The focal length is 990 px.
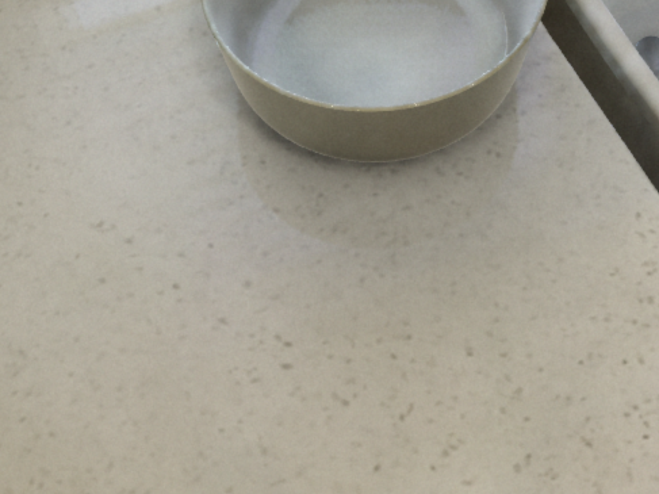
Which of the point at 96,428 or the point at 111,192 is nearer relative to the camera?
the point at 96,428

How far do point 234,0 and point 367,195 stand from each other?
0.443 feet

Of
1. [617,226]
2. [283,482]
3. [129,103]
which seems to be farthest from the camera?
[129,103]

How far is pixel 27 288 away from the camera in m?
0.505

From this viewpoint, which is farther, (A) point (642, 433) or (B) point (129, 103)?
(B) point (129, 103)

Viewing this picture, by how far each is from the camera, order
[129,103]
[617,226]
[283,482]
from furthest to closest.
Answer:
[129,103]
[617,226]
[283,482]

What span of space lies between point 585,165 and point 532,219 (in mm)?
44

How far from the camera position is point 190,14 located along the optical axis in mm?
584

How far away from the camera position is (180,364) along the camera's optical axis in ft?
1.580

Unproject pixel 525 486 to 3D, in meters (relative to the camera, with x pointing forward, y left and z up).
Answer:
(0.445, -0.089, -0.108)

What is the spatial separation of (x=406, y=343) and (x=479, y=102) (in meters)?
0.124

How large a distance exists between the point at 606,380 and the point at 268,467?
0.539 feet

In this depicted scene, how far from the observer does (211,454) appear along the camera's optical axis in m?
0.460

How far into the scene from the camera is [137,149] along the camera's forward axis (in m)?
0.541

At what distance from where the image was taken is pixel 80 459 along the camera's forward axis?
462 mm

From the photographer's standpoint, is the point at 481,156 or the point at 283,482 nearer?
the point at 283,482

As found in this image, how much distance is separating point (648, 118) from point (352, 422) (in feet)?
0.885

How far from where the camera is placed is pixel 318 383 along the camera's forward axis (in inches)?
18.63

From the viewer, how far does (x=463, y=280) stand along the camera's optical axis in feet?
1.621

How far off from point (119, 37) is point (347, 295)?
215mm

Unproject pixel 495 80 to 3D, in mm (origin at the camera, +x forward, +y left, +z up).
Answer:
(477, -80, 80)

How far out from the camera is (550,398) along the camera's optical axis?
46.4 cm

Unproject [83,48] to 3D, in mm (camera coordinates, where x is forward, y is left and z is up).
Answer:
(576, 144, 116)
